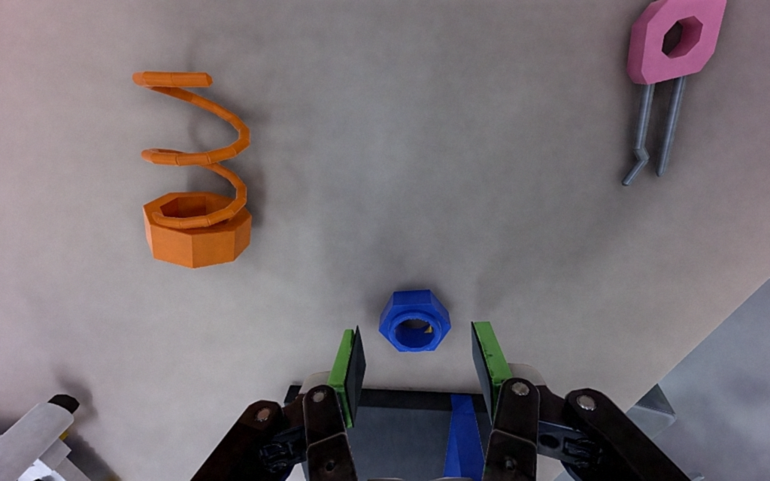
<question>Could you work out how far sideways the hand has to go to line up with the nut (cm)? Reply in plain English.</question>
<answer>0.9 centimetres to the left to line up with the nut.</answer>
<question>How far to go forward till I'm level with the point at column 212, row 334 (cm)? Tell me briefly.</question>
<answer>Something like 2.2 centimetres.</answer>
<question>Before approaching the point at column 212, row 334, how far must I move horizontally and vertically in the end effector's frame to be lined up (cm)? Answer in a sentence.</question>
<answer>To center the point at column 212, row 334 on the tool axis, the gripper moves 12.8 centimetres to the left and 2.1 centimetres down.</answer>
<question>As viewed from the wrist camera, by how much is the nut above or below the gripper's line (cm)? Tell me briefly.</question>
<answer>Roughly 1.6 centimetres up.</answer>
